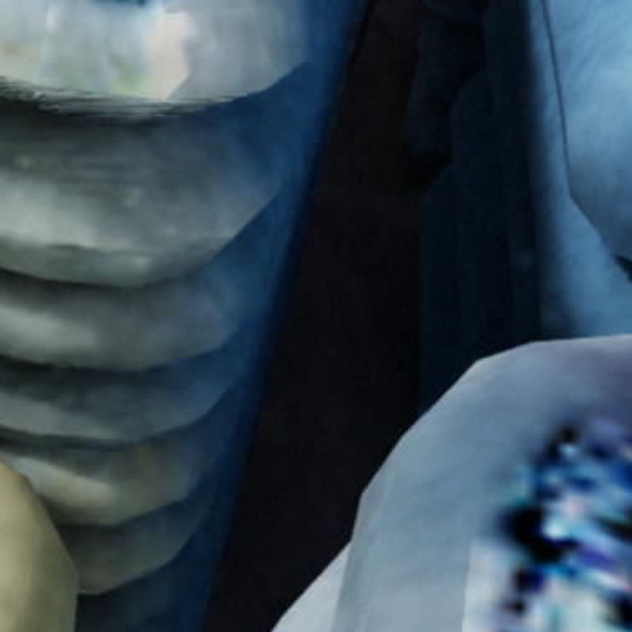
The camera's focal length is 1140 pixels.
lens-to-surface at <52, 610> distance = 3.4 inches.
the surface at <525, 521> depth (from camera) = 2.4 inches.
which farther the surface at <133, 610> or the surface at <474, 157> = The surface at <474, 157>.
sensor-to-surface at <441, 167> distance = 12.3 inches.
